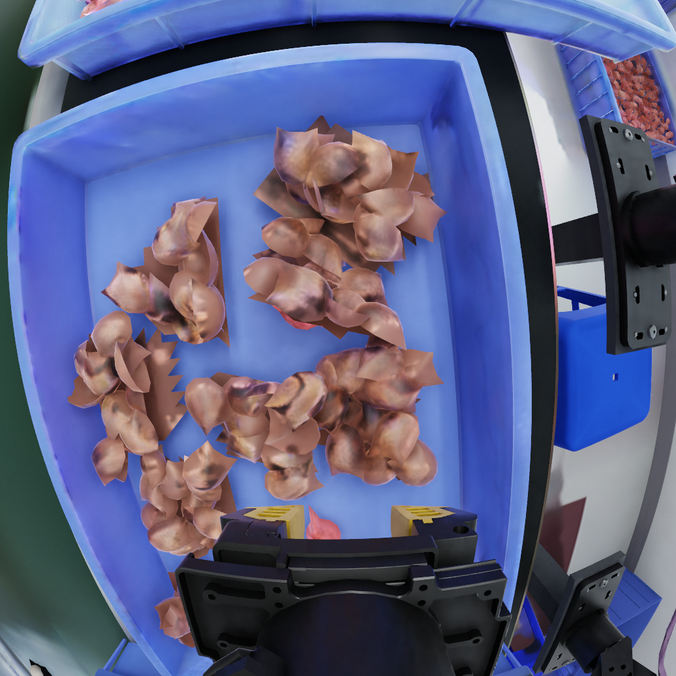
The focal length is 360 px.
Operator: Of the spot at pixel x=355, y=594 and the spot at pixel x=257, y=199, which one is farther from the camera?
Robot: spot at pixel x=257, y=199
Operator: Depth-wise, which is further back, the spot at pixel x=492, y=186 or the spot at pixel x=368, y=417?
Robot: spot at pixel x=368, y=417
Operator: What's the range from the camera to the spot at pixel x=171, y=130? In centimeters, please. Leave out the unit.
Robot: 18.1
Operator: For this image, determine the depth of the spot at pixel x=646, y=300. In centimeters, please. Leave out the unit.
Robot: 22.7
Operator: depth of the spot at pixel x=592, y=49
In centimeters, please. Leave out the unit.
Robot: 20.2
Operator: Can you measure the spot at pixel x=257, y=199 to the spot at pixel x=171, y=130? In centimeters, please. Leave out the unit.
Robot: 7.3
